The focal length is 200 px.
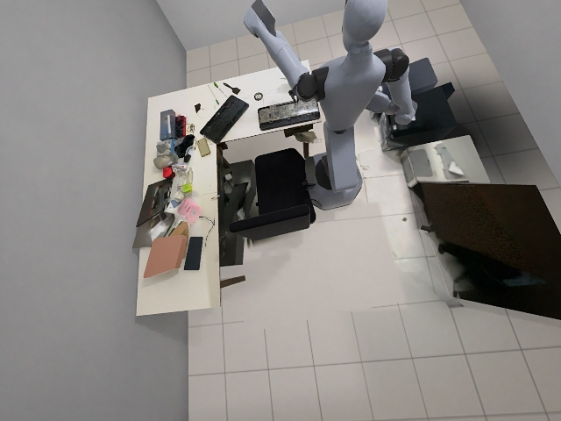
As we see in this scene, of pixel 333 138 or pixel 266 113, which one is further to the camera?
pixel 266 113

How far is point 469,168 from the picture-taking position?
5.747 ft

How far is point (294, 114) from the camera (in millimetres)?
1460

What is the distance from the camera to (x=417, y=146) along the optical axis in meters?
1.866

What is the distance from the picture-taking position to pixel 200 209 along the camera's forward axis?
1.397 meters

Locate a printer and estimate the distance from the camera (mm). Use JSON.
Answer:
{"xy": [437, 167], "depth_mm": 1794}

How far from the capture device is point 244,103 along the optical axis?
1562 mm

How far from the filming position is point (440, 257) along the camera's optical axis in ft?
5.572

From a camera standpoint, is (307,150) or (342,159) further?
(307,150)

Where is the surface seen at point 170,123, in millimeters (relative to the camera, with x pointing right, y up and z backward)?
(-880, 698, -1575)

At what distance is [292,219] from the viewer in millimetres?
1030

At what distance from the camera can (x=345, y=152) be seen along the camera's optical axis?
132.2 cm

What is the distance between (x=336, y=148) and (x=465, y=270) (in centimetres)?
146.6

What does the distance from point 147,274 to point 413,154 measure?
92.82 inches

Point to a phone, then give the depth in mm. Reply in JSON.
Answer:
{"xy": [193, 256], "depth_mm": 1315}

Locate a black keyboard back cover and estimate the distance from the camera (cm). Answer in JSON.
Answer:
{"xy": [230, 113], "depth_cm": 155.7}

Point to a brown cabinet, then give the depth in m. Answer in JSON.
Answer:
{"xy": [481, 231], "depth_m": 1.645}

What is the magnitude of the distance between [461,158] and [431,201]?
487 mm

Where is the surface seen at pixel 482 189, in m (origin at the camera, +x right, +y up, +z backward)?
(1.766, 0.180, -1.721)

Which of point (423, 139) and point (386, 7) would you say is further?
point (423, 139)

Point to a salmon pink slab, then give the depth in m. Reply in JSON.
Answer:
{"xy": [158, 260], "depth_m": 1.237}

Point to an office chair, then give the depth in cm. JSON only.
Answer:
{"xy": [287, 172], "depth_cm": 166.2}

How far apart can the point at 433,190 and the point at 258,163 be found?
159.4cm
